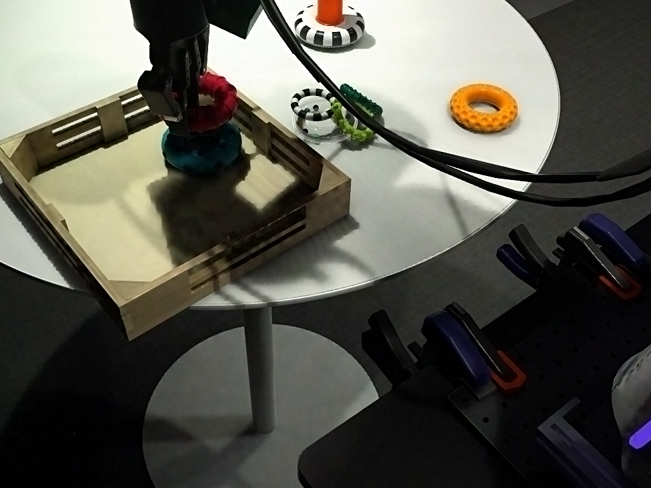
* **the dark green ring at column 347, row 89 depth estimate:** 0.89 m
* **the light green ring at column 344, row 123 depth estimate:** 0.87 m
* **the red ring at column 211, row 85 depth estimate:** 0.82 m
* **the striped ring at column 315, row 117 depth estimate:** 0.88 m
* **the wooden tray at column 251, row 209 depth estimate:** 0.81 m
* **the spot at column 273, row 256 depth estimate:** 0.76 m
